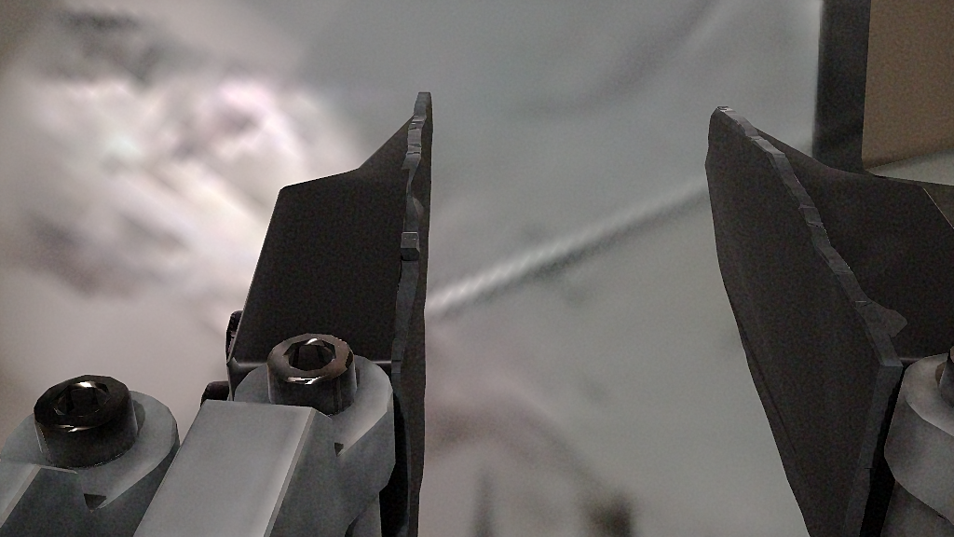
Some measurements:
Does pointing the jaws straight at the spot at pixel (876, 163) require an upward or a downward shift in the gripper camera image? down
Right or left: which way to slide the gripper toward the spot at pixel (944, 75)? right
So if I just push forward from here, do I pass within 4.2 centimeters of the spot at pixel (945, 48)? no
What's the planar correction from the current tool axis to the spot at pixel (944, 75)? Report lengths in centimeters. right by 8.7, down by 3.0
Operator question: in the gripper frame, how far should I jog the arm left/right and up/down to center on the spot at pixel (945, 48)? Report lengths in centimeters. right by 8.7, down by 2.5
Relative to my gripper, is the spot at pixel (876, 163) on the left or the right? right
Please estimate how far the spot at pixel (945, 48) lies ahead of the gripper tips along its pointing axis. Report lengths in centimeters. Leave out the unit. 9.9
